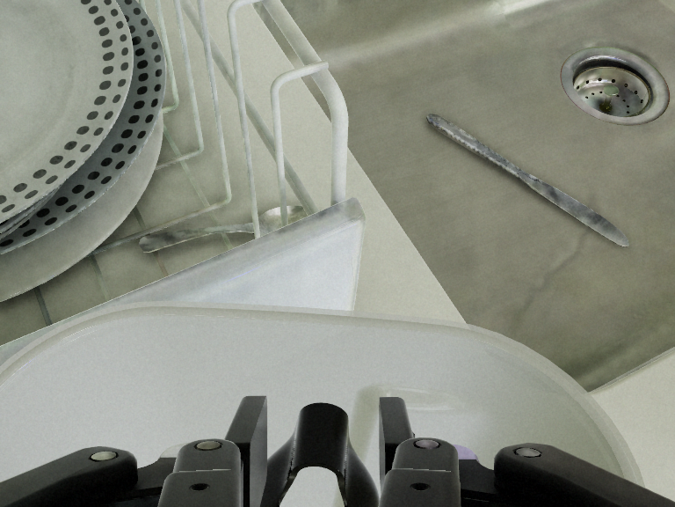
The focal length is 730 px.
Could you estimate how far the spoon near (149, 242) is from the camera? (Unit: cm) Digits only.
43
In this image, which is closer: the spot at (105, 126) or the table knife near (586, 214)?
spot at (105, 126)
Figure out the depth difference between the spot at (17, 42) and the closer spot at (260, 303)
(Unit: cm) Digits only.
14
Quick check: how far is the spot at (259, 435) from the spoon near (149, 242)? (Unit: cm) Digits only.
28
